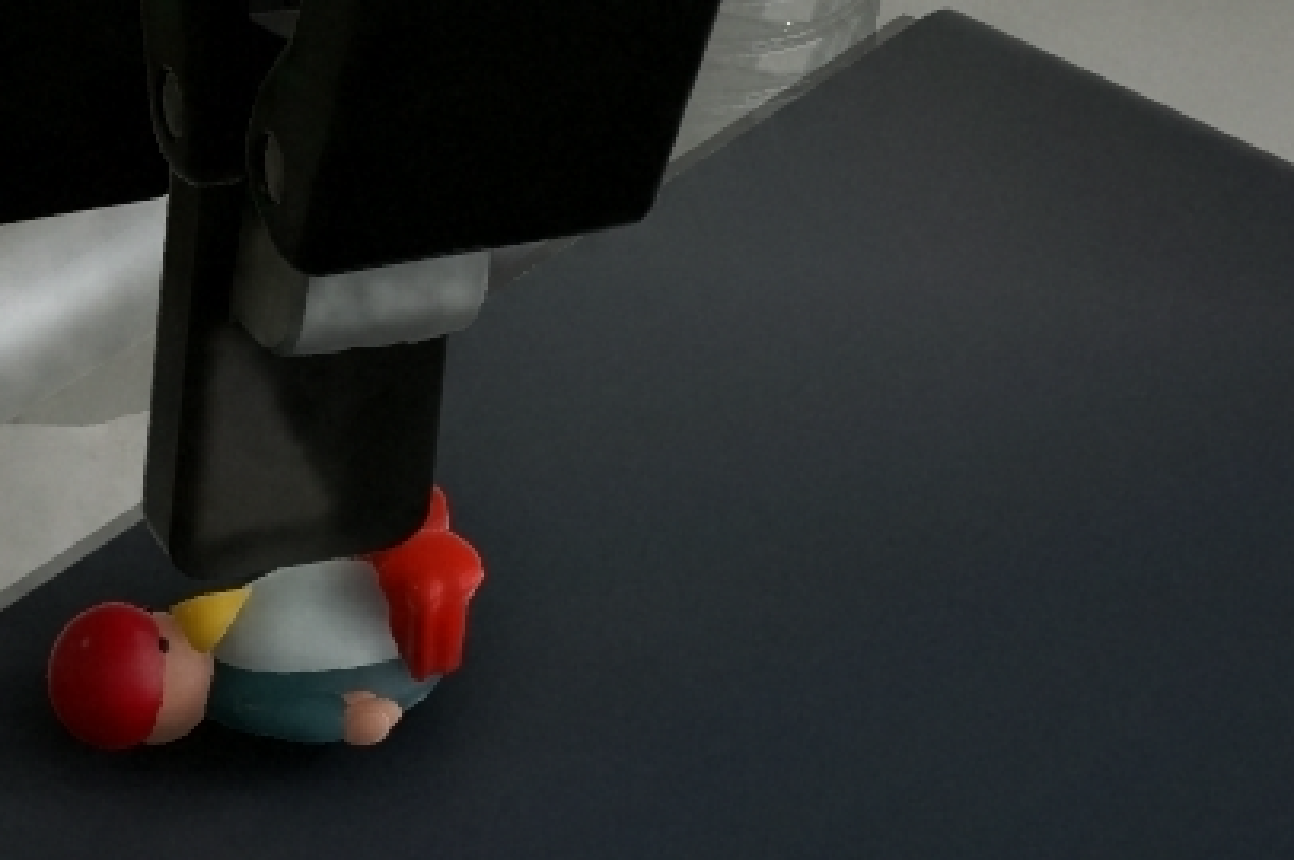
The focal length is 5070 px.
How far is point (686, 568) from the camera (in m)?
0.466
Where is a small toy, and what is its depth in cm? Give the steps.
Pixel: (348, 667)
Opposite edges: (70, 732), (474, 591)
Apparent span = √((474 - 70)² + (732 - 591)²) = 428 px
Physical span ≈ 3.6 cm
Depth = focal length × physical span / apparent span = 5070 × 3.6 / 428 = 42.6 cm
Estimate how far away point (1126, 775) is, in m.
0.449
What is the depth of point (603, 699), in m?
0.450
